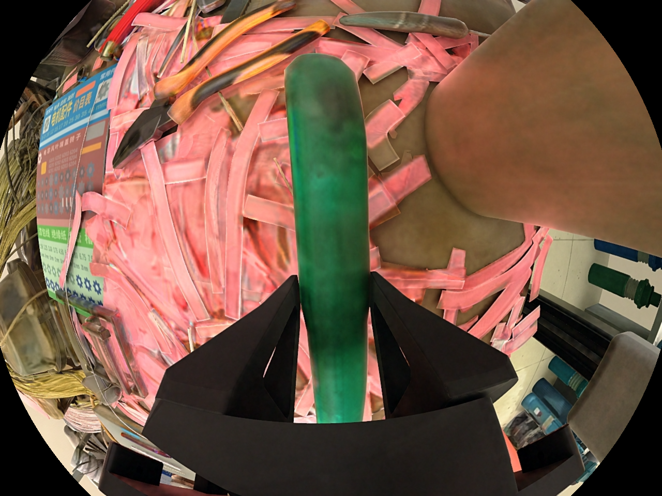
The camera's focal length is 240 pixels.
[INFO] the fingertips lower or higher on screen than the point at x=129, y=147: lower
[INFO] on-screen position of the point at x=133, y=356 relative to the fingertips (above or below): below
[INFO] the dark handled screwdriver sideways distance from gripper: 1.9 in right
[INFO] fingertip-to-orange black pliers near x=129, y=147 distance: 7.3 in
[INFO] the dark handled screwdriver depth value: 4.4 in
